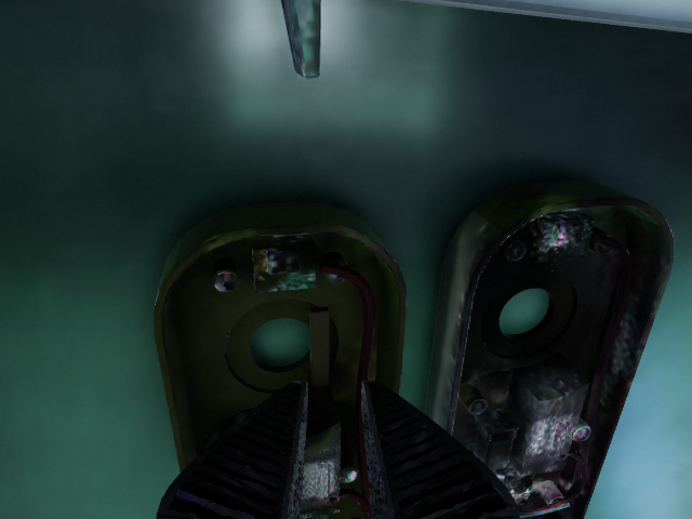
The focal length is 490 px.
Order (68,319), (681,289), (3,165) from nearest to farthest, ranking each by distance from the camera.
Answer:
(3,165)
(68,319)
(681,289)

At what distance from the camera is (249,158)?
0.449 feet

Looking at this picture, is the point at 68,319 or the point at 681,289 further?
the point at 681,289

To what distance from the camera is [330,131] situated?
0.456ft

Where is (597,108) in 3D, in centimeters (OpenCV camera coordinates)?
(7.9, -4.7, 15.6)

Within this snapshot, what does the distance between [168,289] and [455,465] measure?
82 mm

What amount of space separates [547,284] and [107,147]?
0.149m

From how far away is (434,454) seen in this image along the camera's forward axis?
4.45 inches

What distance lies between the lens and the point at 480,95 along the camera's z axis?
145 mm

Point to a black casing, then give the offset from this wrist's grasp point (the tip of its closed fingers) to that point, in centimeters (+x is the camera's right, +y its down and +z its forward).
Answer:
[620, 250], offset (9.2, -4.2, 1.6)

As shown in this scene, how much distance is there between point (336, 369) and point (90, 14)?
126 mm

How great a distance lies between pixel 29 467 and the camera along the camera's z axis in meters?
0.165

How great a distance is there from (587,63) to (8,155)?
0.165 m

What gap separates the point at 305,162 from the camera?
0.141 meters

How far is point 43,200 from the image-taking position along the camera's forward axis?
0.423 feet

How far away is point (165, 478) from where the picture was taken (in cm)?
18.1

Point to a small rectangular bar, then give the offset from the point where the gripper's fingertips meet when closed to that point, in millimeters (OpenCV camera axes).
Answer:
[317,340], offset (-6, -13, 12)

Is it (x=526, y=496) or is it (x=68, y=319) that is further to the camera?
(x=526, y=496)

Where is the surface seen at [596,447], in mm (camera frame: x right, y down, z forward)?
(100, 75, 199)
